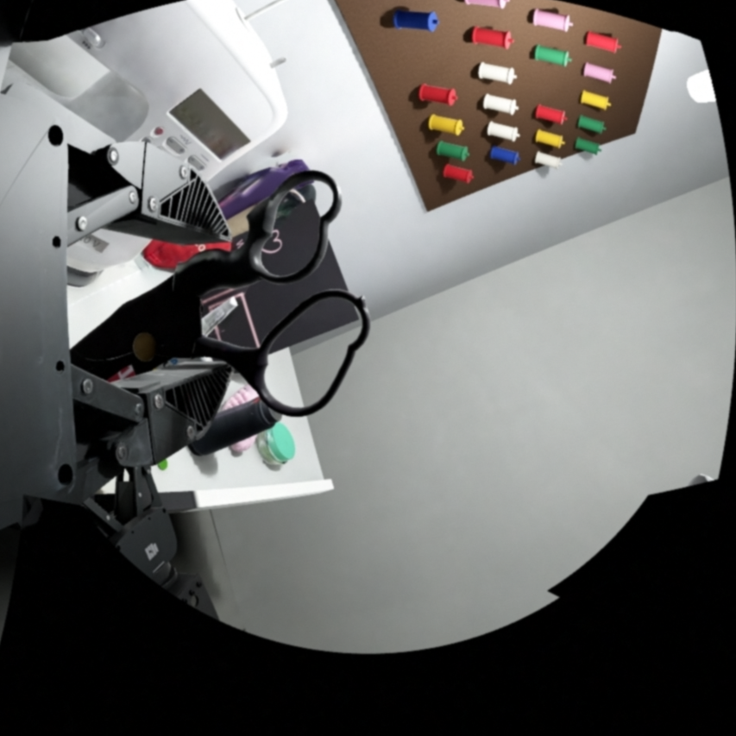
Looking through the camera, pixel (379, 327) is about 1.57 m away.
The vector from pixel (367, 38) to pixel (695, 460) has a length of 1.44 m.
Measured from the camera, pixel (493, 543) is 1.28 m away.
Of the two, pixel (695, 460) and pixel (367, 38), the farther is pixel (695, 460).
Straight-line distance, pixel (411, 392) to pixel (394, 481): 0.31 m.
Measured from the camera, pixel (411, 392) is 1.48 m away.
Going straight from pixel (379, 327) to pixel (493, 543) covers 0.84 m.
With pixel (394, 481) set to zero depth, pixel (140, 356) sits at -1.25 m.
